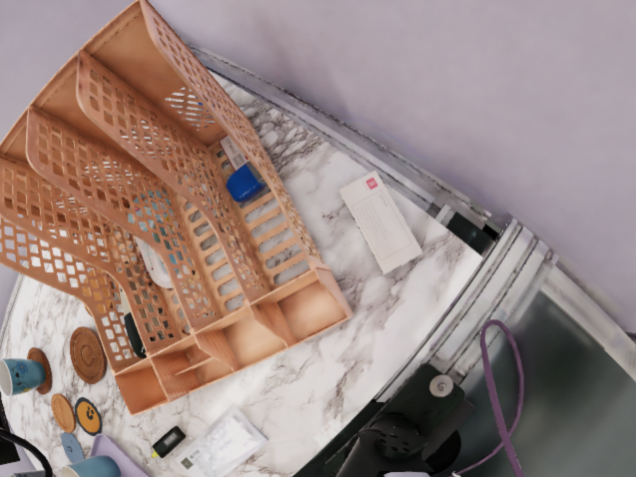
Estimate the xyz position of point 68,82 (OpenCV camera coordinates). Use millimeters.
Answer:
(-252, -158, 233)

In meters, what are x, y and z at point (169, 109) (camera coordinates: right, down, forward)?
(-0.186, -0.162, 0.355)

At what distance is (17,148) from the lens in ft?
0.818

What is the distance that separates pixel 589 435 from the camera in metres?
0.296

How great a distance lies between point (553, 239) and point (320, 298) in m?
0.314

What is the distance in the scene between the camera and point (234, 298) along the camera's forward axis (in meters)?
0.434

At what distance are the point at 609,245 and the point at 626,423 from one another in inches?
13.05

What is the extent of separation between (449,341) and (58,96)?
0.533 meters

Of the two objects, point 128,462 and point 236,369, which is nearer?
point 236,369

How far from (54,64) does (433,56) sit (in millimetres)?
634

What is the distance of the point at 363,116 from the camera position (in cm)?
41.9

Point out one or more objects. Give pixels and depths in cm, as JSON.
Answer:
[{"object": "large blue cup", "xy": [15, 378], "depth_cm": 40.1}, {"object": "dark brown coaster", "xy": [39, 355], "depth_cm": 50.3}, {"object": "light brown coaster", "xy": [57, 405], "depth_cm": 47.8}, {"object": "orange storage box", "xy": [262, 327], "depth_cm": 39.6}, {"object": "white package", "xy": [240, 430], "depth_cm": 39.8}]

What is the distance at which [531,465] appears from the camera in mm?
311

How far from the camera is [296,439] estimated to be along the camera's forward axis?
0.387m

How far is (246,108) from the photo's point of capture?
0.478m

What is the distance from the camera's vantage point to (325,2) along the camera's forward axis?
0.777ft

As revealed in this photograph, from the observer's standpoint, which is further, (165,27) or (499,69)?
(165,27)

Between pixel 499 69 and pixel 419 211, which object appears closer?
pixel 499 69
